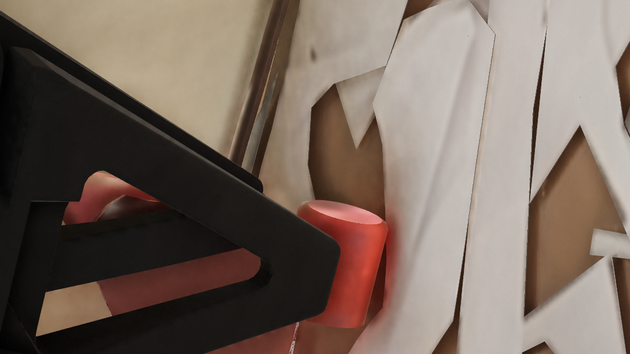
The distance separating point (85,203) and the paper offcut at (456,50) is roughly 105 mm.
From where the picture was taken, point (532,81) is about 386 mm away.
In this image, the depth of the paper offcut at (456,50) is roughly 412 mm.
